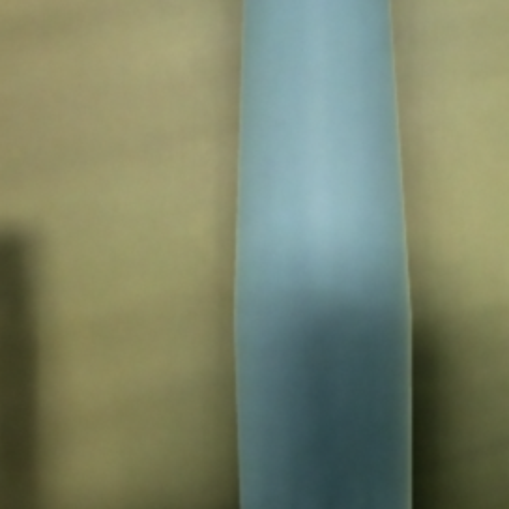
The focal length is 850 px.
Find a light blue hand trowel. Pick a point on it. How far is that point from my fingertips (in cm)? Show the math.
Where the fingertips would meet: pixel (352, 255), depth ~ 7.7 cm
Light blue hand trowel: pixel (300, 487), depth ~ 9.8 cm
Ahead = object depth - fingertip depth = 9.8 - 7.7 = 2.1 cm
Right of the fingertips ~ -0.6 cm
Down from the fingertips ~ 2.7 cm
Total distance = sqrt(ahead**2 + right**2 + down**2) = sqrt(2.1**2 + (-0.6)**2 + 2.7**2) = 3.5 cm
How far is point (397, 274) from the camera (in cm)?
10.0
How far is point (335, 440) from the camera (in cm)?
9.7
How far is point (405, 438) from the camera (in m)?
0.103
